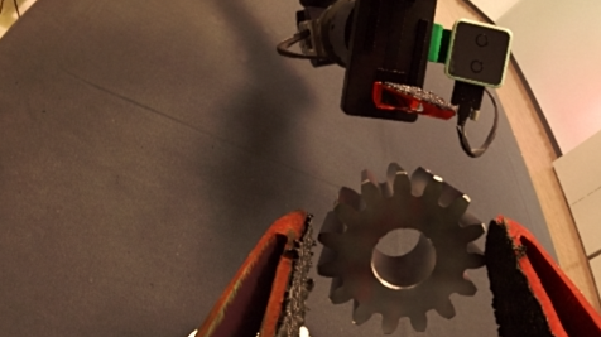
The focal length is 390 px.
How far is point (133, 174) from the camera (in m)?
0.266
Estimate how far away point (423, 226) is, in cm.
9.0
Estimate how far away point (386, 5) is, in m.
0.228
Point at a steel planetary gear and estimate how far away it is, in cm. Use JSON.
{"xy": [441, 260], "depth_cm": 9.1}
